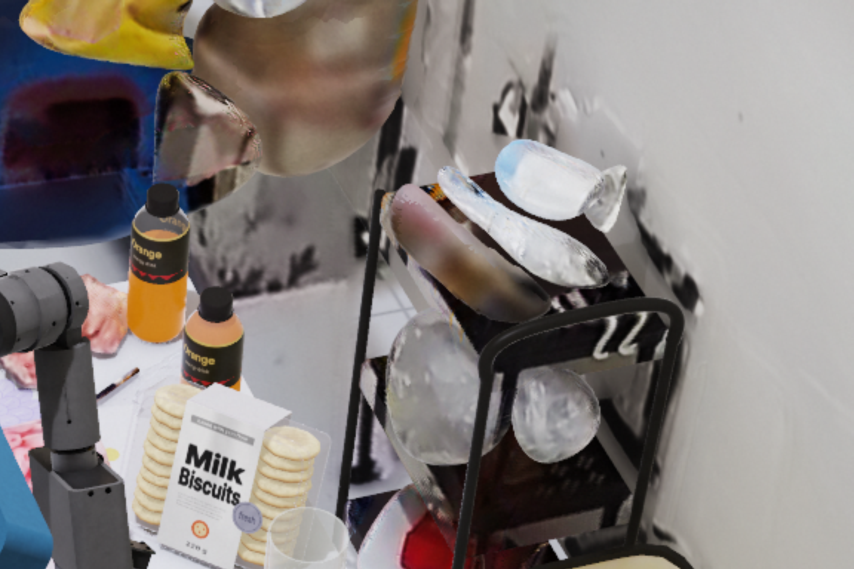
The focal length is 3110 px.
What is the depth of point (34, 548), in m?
2.113
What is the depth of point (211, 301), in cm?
282.3
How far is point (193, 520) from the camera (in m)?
2.794
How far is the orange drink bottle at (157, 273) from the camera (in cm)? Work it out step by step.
Physical size ~ 5.7 cm
Edges: (129, 272), (188, 276)
Size in pixels = sqrt((188 - 129)**2 + (276 - 272)**2) = 59 px
Distance = focal length * physical size / size in pixels = 3110 * 5.7 / 59 = 300.5 cm
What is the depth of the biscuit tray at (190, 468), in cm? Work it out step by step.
Physical size ~ 15.6 cm
Edges: (184, 555), (248, 395)
Size in pixels = sqrt((248 - 184)**2 + (555 - 395)**2) = 172 px
Distance = focal length * physical size / size in pixels = 3110 * 15.6 / 172 = 282.1 cm
